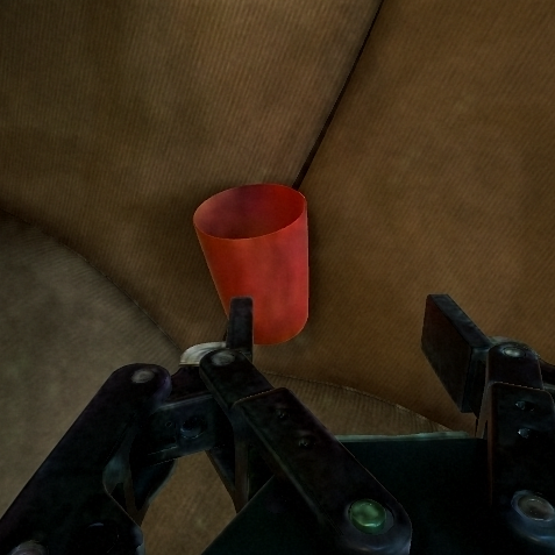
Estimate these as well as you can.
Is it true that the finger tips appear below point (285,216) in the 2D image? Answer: Yes.
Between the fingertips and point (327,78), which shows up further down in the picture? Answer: The fingertips.
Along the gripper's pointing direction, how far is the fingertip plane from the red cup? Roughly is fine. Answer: 12 cm.
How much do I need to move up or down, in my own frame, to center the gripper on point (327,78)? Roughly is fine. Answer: 8 cm up.
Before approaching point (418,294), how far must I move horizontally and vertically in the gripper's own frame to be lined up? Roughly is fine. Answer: 8 cm to the right; 6 cm down.
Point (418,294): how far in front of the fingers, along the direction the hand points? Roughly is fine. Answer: 15 cm.
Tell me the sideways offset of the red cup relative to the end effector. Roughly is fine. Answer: 3 cm to the left.
